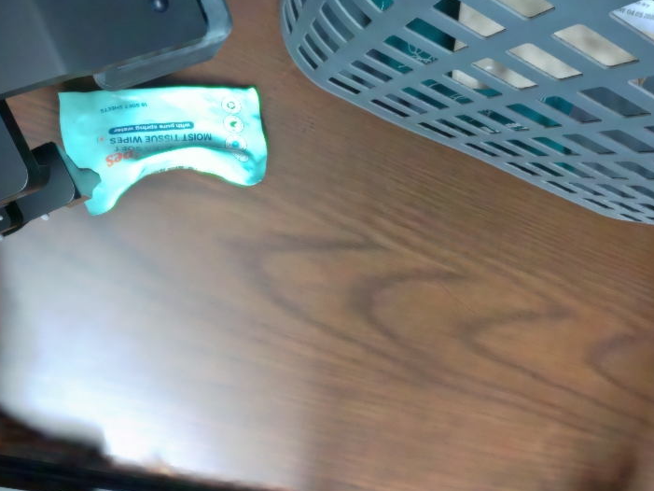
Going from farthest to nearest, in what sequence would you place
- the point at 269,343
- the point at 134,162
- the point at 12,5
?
the point at 269,343
the point at 134,162
the point at 12,5

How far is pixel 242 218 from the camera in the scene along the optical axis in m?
0.342

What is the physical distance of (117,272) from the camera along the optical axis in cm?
31.6

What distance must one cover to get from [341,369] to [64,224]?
0.220 metres

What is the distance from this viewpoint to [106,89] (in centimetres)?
14.8

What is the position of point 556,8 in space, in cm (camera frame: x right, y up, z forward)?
(6.8, 7.1, 15.3)

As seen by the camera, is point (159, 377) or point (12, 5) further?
point (159, 377)

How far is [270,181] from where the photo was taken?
34.7cm

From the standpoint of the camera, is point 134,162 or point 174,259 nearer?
point 134,162

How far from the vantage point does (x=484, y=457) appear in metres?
0.423

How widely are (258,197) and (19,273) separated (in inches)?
6.34

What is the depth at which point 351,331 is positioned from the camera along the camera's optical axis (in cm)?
37.5

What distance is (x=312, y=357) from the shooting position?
366 millimetres

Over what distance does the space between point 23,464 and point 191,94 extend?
0.840 feet

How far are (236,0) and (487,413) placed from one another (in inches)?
14.78

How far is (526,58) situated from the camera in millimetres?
257

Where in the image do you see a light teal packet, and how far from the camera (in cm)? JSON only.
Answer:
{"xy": [238, 153], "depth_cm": 30.5}

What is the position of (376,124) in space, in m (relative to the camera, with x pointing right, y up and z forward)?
(0.035, 0.090, 0.371)
